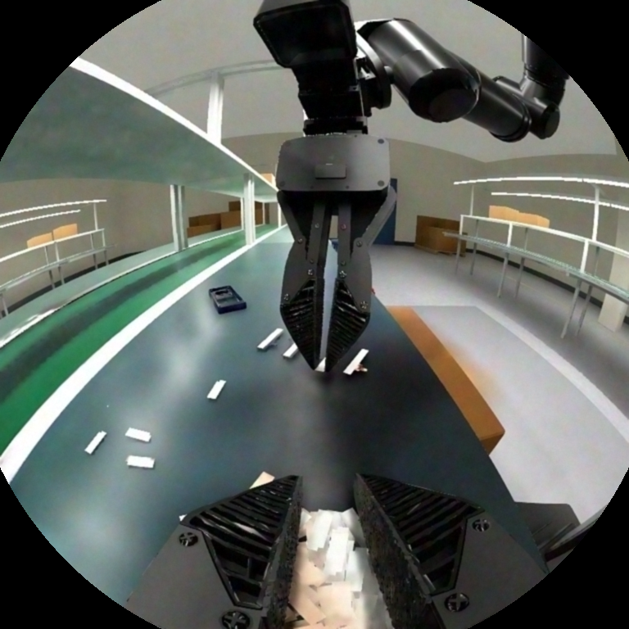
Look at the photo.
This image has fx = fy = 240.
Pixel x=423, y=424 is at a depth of 147 millimeters.
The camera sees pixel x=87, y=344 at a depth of 233 millimeters.
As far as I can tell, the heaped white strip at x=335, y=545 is 73 millimeters from the camera.
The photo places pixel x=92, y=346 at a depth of 231 millimeters.
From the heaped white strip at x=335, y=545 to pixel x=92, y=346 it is 360 millimeters.
